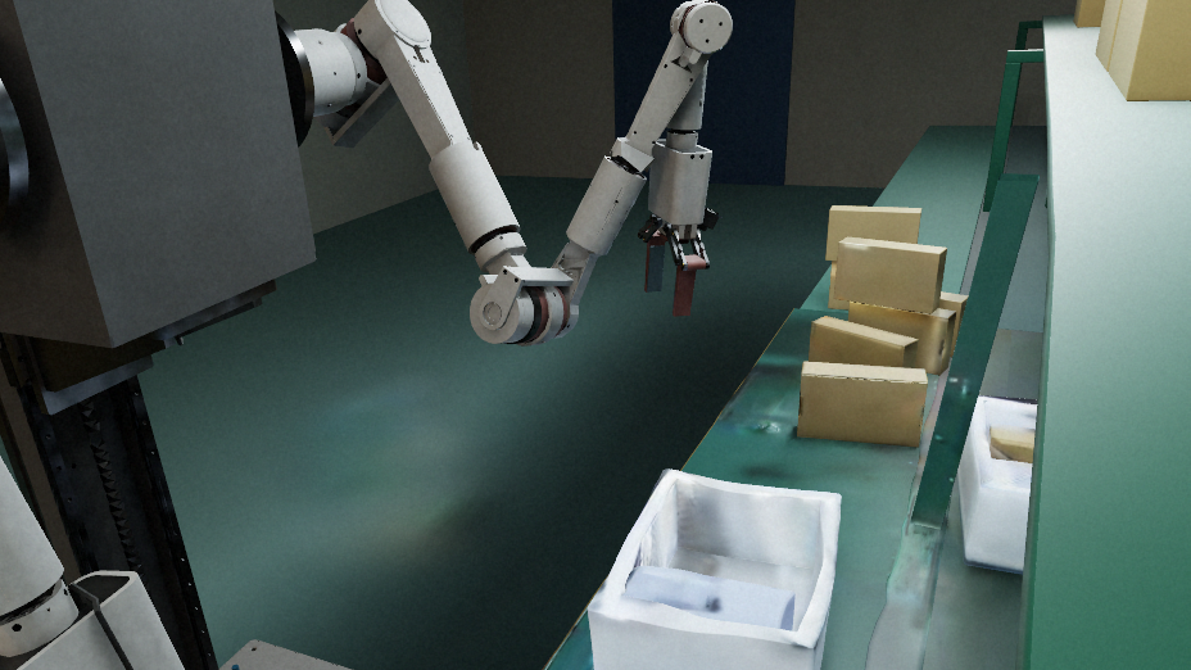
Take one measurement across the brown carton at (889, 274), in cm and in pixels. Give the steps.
True size ≈ 11.4 cm
Edge pixels: (886, 306), (893, 241)
Size in pixels = √((893 - 886)² + (306 - 241)²) = 65 px
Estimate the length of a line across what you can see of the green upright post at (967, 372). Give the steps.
True size ≈ 44.2 cm
Edge pixels: (928, 527), (1019, 174)
Size in pixels = √((1019 - 928)² + (527 - 174)²) = 365 px
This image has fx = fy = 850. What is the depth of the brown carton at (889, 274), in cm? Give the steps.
Depth = focal length · true size / size in pixels = 850 · 11.4 / 65 = 149.1 cm
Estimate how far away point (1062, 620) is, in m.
0.255
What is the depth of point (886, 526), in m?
1.095
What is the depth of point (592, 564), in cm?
231.8
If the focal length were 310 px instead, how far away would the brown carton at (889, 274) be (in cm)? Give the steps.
Depth = focal length · true size / size in pixels = 310 · 11.4 / 65 = 54.4 cm
